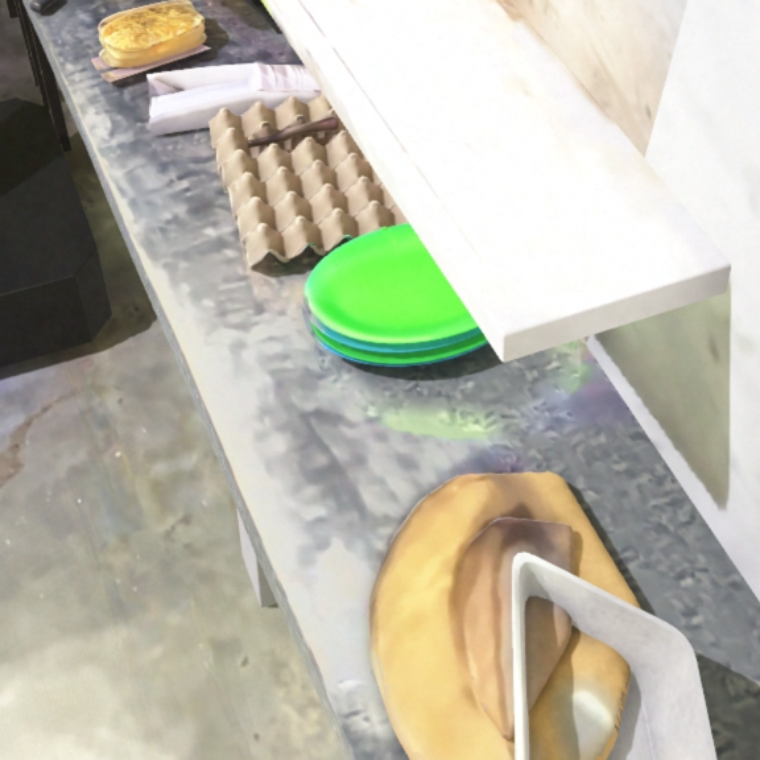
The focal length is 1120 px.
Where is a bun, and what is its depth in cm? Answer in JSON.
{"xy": [153, 46], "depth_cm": 167.7}
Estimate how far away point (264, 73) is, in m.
1.615
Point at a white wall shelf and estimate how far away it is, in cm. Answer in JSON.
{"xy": [517, 139], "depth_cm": 115.4}
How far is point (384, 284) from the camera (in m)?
1.386
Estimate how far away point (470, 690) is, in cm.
106.3
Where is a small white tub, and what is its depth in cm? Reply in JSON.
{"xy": [644, 730], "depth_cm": 106.5}
